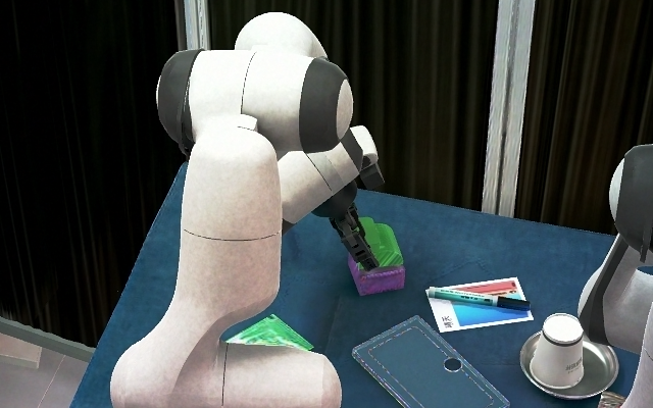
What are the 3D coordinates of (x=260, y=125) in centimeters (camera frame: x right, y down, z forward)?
(-7.2, -8.5, 213.5)

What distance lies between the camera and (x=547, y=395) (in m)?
2.684

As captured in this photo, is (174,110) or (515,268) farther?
(515,268)

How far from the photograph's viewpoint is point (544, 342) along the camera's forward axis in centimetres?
266.1

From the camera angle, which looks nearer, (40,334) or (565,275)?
(565,275)

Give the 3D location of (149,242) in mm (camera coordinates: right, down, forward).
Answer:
(-260, 56, 2888)

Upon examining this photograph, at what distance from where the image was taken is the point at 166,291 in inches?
110.73

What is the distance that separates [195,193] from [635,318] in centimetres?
57.6

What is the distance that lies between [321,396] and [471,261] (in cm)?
77.2

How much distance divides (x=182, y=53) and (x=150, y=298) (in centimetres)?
69.7

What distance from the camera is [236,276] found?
210.1 cm

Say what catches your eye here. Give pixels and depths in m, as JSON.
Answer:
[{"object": "white cup", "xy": [559, 345], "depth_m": 2.646}, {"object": "postcard", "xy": [456, 315], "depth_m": 2.791}, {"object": "clear plastic lid", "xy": [394, 366], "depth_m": 2.701}]

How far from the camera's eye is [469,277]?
9.358ft

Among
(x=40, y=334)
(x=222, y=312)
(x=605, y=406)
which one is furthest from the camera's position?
(x=40, y=334)

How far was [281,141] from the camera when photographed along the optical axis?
2146 mm

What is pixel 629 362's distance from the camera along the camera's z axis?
2735mm

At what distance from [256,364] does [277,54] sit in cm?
34.2

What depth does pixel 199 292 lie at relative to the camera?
2.113 meters
